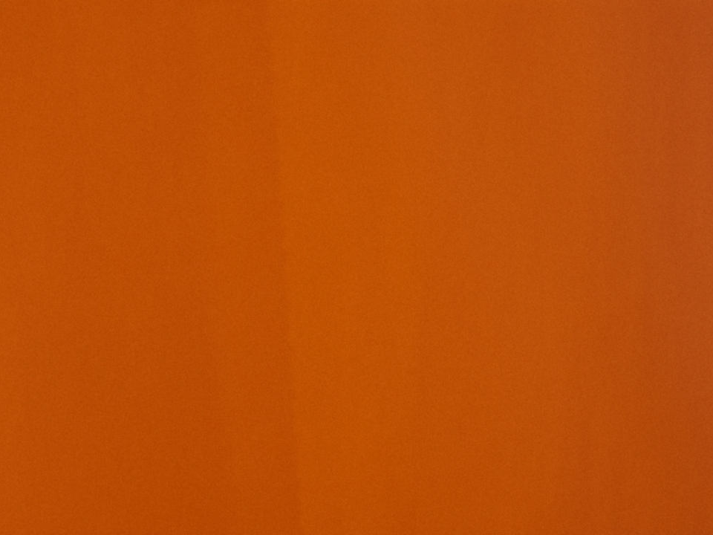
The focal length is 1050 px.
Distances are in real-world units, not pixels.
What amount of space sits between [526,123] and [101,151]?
0.01 meters

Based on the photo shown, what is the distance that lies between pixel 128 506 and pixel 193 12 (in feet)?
0.05

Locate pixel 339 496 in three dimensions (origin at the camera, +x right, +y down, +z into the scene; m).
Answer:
(0.000, 0.007, 0.031)

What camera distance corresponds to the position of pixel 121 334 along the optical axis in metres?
0.03

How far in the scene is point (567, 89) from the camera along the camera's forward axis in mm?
32

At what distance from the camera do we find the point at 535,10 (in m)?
0.03

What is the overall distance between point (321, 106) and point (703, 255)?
0.53 inches

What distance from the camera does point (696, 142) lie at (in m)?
0.03

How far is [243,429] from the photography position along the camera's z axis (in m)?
0.03

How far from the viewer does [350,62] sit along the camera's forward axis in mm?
31

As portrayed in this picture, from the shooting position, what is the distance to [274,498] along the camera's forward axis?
0.03 metres

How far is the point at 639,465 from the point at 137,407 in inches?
0.62

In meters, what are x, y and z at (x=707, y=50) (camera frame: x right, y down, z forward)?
(0.011, -0.007, 0.035)

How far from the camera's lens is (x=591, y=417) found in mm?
33

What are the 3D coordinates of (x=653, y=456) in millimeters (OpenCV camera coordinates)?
(9, 6, 33)

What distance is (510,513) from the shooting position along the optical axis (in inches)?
1.25
